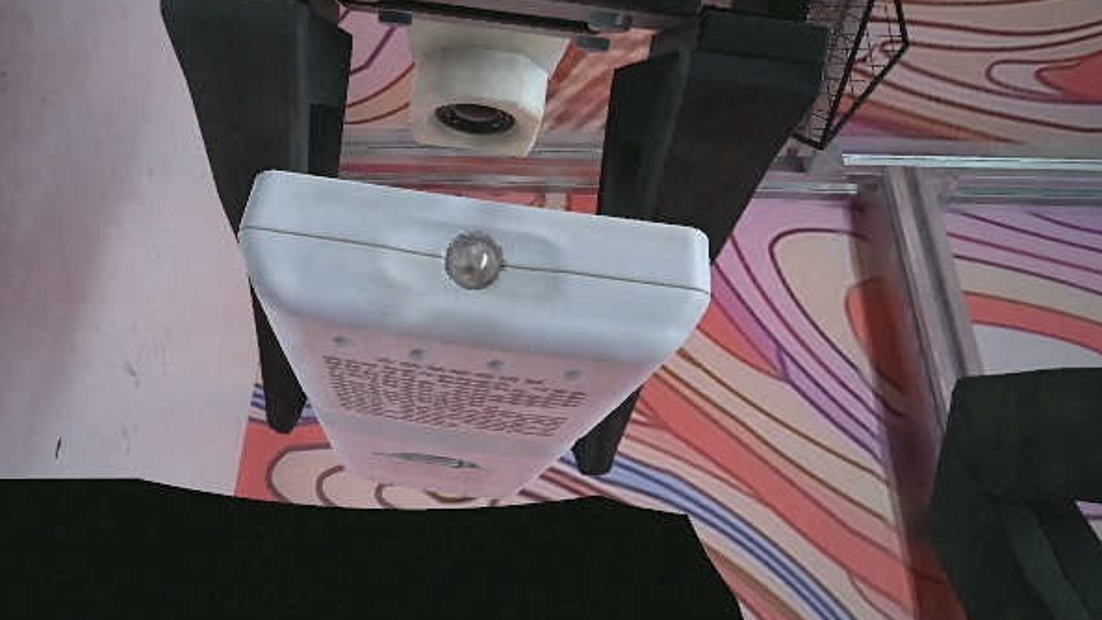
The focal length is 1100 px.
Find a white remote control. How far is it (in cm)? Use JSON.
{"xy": [407, 277], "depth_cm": 11.4}
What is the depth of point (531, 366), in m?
0.121
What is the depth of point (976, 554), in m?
0.091
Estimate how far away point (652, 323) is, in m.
0.112
